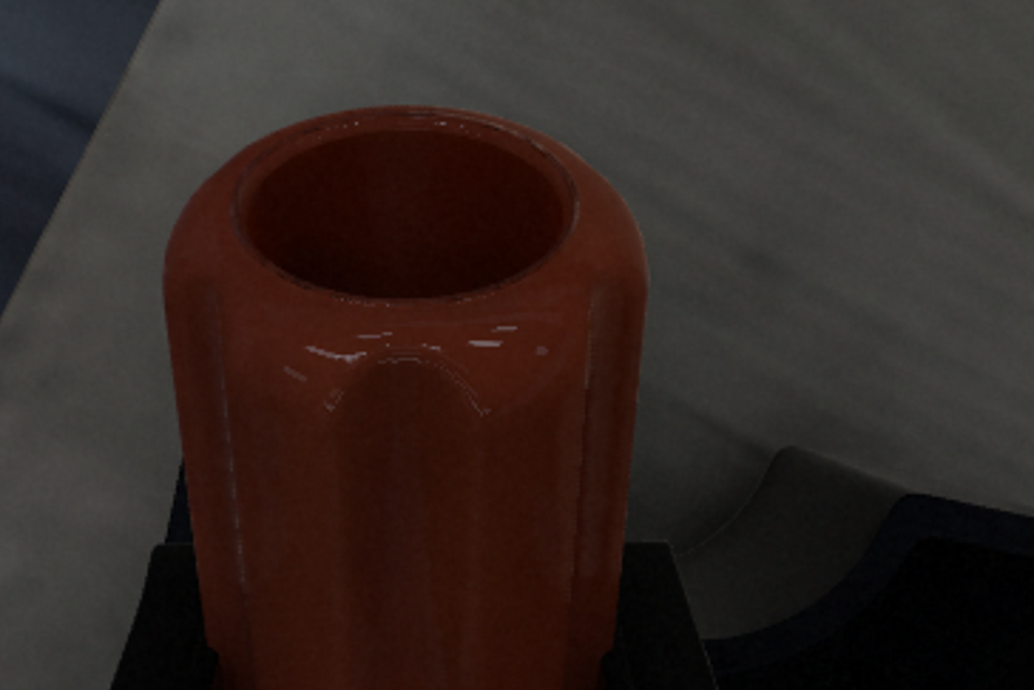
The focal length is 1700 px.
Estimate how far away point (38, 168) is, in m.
1.064
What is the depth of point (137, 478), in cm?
22.0
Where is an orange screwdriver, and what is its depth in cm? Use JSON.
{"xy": [427, 330], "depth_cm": 9.2}
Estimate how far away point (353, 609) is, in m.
0.103
